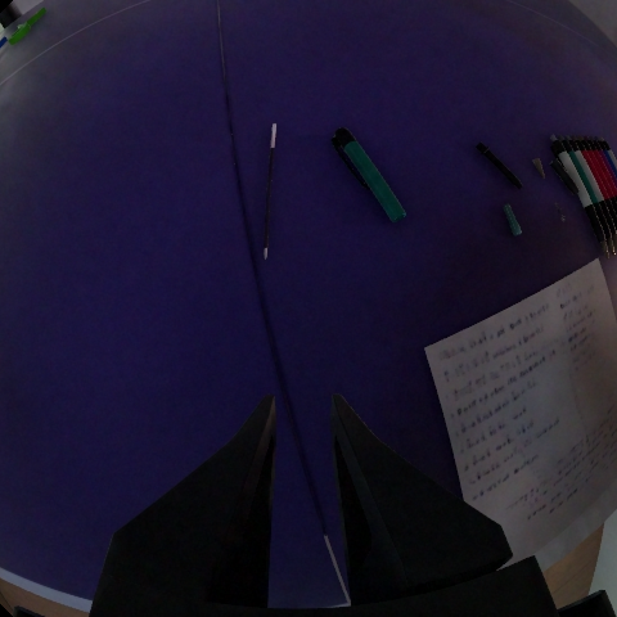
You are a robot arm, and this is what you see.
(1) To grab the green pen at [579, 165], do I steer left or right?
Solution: right
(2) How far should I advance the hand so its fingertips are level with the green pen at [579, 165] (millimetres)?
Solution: approximately 154 mm
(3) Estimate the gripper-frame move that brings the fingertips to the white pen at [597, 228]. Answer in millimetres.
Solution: 281 mm right; 62 mm up; 115 mm forward
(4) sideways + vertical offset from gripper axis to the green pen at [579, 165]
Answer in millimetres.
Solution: 283 mm right; 122 mm up
